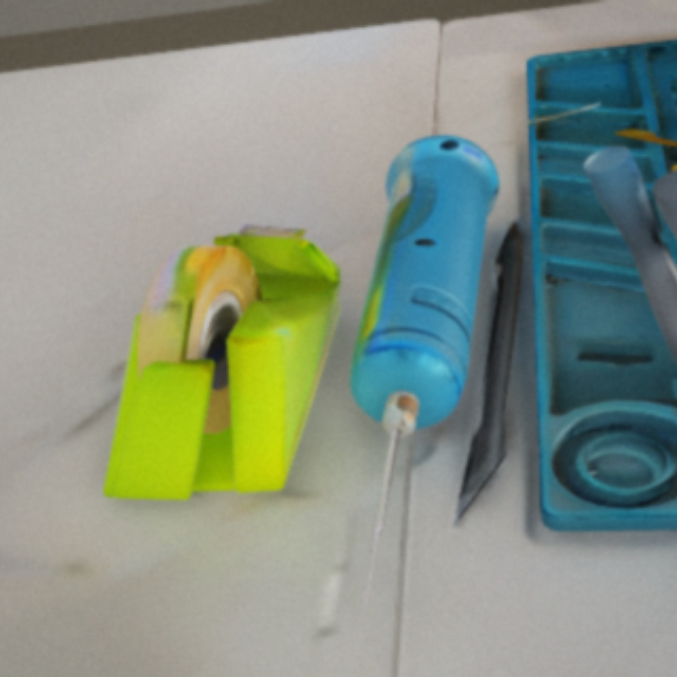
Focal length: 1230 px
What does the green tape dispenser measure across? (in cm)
6.2 cm.
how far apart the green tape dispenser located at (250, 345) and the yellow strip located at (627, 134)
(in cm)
22.2 cm.
